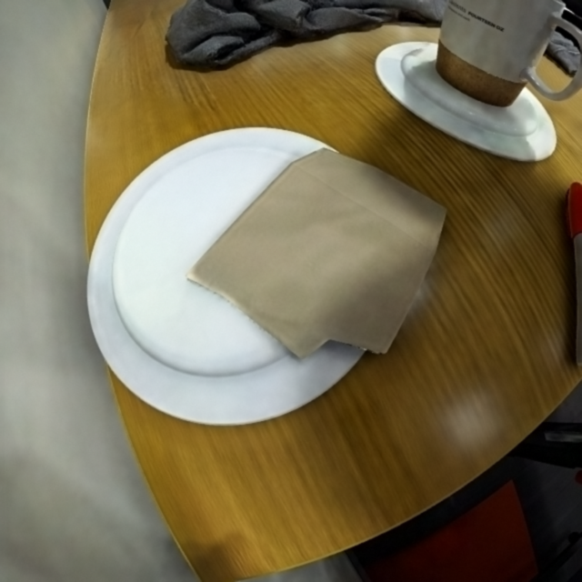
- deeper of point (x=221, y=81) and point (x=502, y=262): point (x=221, y=81)
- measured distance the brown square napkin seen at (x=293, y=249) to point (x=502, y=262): 123 millimeters
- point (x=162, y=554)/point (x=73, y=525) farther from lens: point (x=162, y=554)
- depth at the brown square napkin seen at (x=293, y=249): 142 millimeters
